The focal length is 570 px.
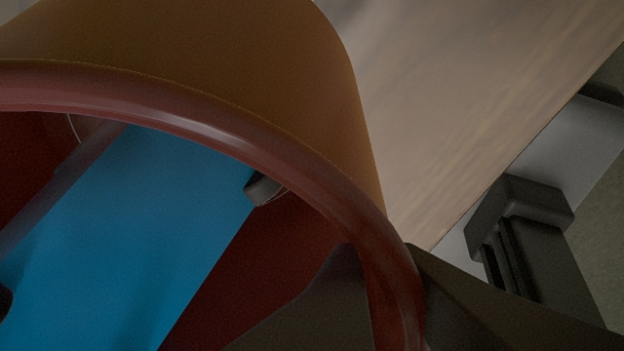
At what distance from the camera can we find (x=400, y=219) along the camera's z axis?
24.1 centimetres

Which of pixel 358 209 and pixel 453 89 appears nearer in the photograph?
pixel 358 209

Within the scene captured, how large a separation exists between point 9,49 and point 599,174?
3.668 ft

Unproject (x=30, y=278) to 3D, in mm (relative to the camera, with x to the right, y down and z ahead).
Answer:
(-44, 16, 90)

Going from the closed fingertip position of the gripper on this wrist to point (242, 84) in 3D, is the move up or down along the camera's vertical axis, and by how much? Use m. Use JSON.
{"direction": "up", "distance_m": 0.029}

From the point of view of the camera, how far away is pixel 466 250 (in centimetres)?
115.8

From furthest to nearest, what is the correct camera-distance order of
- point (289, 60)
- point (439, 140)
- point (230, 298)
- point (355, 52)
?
1. point (439, 140)
2. point (355, 52)
3. point (230, 298)
4. point (289, 60)

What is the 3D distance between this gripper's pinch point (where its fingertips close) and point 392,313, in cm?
2.9

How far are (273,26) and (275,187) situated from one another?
3.9cm

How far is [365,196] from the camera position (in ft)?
0.220

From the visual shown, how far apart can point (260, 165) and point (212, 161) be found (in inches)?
2.24

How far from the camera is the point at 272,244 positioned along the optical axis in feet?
0.498

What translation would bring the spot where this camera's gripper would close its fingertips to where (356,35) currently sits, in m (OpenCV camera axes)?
(0.004, -0.065, 0.088)

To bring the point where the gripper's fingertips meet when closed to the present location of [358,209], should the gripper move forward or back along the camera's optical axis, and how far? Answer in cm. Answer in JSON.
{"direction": "back", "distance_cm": 4.0}

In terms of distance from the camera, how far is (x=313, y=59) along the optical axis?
0.318 feet

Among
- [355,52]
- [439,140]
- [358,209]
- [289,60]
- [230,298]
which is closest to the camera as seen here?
[358,209]

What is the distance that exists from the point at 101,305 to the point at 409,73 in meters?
0.137

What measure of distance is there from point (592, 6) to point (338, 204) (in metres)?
0.159

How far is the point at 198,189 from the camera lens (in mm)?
114

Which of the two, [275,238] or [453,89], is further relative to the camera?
[453,89]

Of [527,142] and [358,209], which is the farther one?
[527,142]

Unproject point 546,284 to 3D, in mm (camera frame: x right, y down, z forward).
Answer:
(354, 164, 864)

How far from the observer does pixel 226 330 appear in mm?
135

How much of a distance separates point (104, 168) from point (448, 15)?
5.12 inches

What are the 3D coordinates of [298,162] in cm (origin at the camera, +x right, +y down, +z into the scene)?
(-0.1, -0.1, 6.2)

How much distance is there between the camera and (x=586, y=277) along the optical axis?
4.858 feet

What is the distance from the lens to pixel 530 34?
0.626 ft
